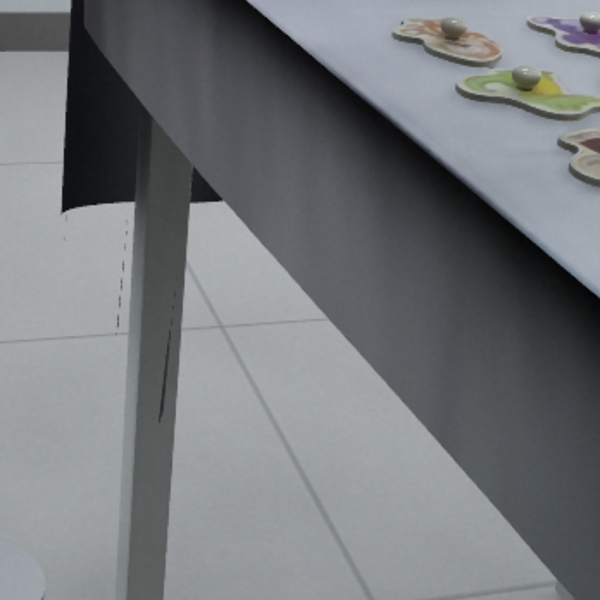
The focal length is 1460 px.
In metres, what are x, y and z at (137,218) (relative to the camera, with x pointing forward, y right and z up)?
(1.147, -0.128, 0.064)

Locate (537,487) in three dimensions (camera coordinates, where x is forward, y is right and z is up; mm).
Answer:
(535, 86, -68)

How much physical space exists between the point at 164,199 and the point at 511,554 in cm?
67.7

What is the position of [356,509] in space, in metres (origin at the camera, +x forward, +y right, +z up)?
(1.641, 0.063, -0.233)

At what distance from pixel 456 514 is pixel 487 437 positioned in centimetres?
110.4

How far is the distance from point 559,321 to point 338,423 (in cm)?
130.3

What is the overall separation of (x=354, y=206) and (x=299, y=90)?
0.257 ft

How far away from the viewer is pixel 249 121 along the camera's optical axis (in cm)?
77.7

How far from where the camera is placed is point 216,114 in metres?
0.826

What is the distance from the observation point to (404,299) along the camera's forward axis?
24.47 inches

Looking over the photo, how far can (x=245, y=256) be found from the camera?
86.50 inches

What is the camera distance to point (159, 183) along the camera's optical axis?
1113 millimetres

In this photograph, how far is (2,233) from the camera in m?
2.189

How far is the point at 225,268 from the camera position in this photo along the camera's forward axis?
2154mm

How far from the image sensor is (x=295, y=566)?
5.054 ft

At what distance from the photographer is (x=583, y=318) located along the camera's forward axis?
0.489 metres

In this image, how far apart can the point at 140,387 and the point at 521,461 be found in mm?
682
